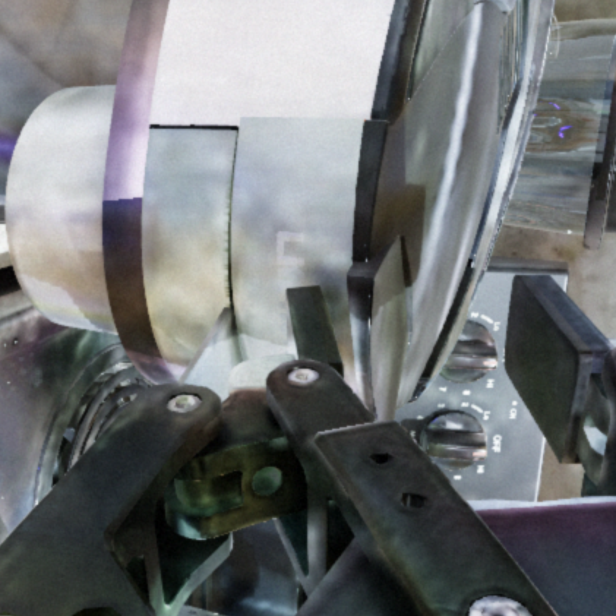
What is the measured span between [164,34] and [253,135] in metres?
0.033

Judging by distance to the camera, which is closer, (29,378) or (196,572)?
(196,572)

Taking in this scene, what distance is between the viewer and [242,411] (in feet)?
0.420

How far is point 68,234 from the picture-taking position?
0.199 m

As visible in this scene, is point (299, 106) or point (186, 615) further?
point (186, 615)

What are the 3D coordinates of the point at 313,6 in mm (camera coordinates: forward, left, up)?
(172, -1, 61)

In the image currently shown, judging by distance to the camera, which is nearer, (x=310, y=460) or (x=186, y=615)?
(x=310, y=460)

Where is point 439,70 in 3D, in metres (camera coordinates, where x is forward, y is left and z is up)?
(0.183, -0.027, 0.050)

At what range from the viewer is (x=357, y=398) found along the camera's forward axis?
12.0 cm

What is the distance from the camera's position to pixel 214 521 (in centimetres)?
12.2

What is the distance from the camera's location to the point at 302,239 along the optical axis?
16.8 cm

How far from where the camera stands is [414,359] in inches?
8.37

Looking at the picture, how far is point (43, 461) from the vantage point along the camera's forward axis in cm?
50.4

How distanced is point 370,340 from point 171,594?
0.222 feet

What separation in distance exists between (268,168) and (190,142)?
0.063 feet

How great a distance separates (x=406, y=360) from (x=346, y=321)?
0.125 ft

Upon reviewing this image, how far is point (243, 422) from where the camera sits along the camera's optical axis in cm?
12.5

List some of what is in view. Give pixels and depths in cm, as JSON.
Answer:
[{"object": "stove knob", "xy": [466, 444], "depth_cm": 64.8}]
